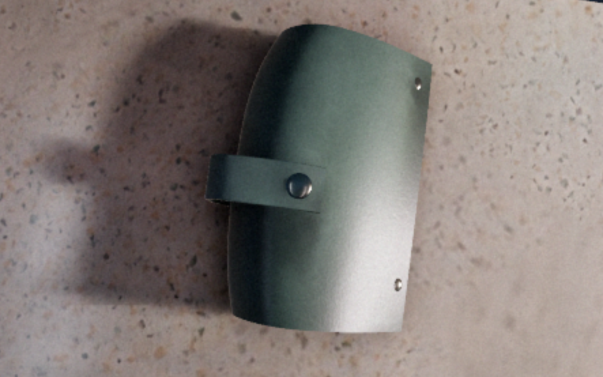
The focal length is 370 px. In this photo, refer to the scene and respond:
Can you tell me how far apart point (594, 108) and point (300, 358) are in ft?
0.50

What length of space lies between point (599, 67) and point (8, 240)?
23.7cm

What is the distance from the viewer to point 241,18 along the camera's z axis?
0.15 meters

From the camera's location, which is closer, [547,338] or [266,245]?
[266,245]

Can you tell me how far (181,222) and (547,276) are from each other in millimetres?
142

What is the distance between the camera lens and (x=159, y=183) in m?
0.14

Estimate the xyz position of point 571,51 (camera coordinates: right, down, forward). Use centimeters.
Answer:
(10.4, -5.2, 16.5)

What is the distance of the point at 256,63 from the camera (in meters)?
0.15

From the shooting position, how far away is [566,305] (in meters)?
0.15

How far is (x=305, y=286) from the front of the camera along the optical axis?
114 millimetres

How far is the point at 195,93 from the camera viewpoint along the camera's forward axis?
0.14 metres

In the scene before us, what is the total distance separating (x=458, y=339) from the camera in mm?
140

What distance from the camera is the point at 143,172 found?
0.14 m

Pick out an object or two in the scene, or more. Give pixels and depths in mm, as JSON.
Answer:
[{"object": "grey-green case", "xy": [355, 177], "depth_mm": 128}]

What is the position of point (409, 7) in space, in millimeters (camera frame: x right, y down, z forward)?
(40, -69, 160)

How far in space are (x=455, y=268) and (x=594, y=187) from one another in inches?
2.52

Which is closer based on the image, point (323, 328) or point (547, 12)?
point (323, 328)

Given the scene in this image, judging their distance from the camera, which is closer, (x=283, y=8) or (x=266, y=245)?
(x=266, y=245)
